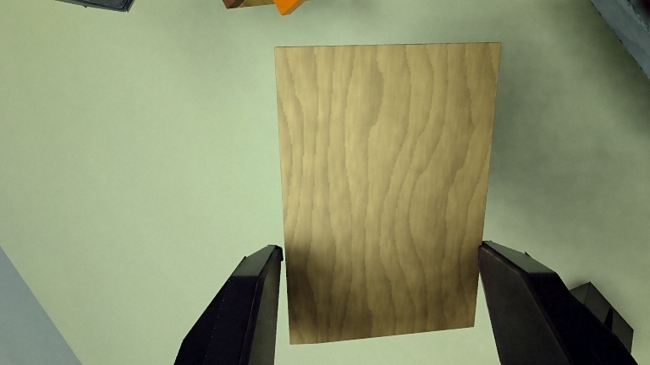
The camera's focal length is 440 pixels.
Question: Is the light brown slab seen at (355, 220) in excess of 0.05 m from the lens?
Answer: yes

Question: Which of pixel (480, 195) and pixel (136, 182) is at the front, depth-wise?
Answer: pixel (480, 195)

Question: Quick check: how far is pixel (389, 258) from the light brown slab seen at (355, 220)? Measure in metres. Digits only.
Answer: 0.015

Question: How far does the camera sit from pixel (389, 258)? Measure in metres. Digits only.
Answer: 0.118

